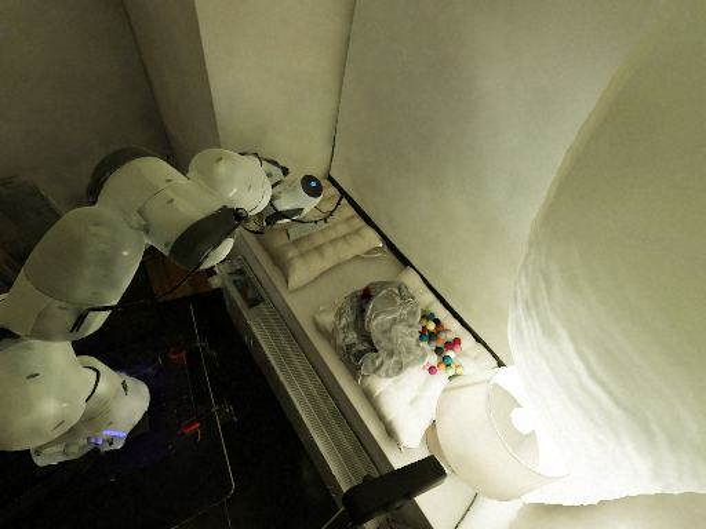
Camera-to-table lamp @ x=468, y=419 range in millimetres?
596 mm

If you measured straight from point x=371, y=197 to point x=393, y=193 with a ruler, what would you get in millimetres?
135 mm

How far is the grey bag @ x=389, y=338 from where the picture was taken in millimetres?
863 mm

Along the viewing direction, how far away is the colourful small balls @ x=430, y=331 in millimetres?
932 mm

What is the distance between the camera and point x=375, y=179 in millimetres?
1106 mm

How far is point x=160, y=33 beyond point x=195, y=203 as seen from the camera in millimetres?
568 mm

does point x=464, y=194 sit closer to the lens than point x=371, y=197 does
yes

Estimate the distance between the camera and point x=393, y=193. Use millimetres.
1057 mm

